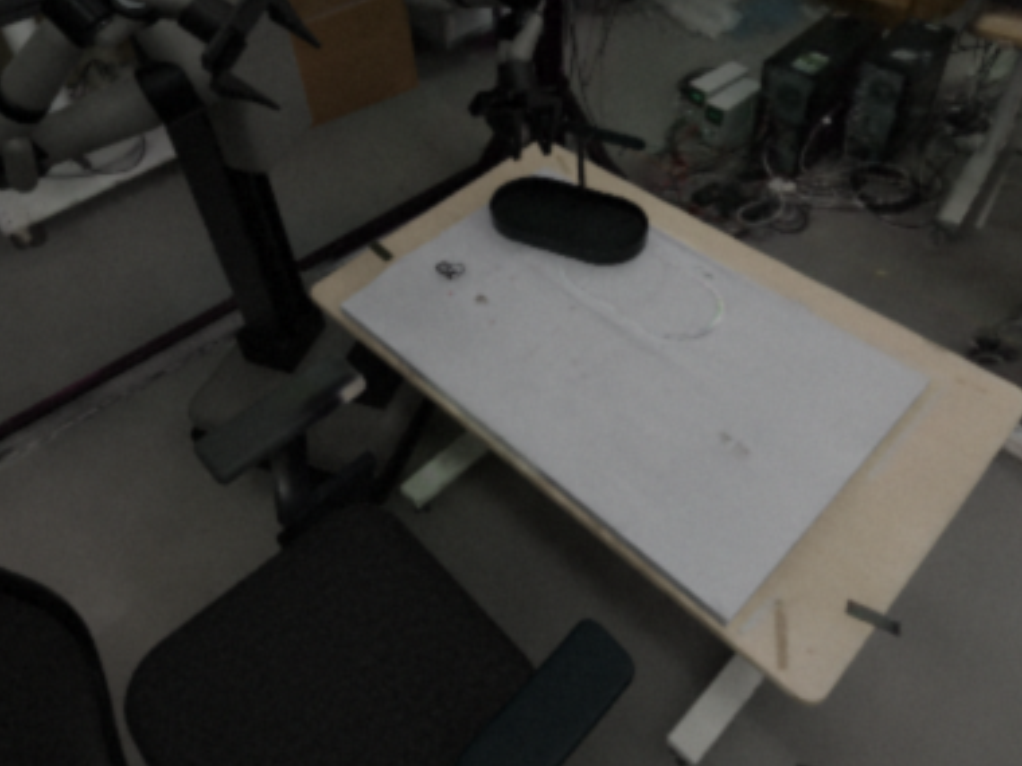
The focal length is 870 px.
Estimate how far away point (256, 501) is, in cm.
192.9
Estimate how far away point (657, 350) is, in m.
1.352
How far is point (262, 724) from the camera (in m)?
1.173
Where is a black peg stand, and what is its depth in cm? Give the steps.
Position in the image: (576, 227)
Edges: (560, 255), (592, 126)
Apparent size = √((592 − 560)² + (255 − 126)²) = 133 px
Actual size ≈ 22.7 cm
Distance from the camera = focal length × actual size ÷ apparent size = 870 × 22.7 ÷ 133 = 148.5 cm
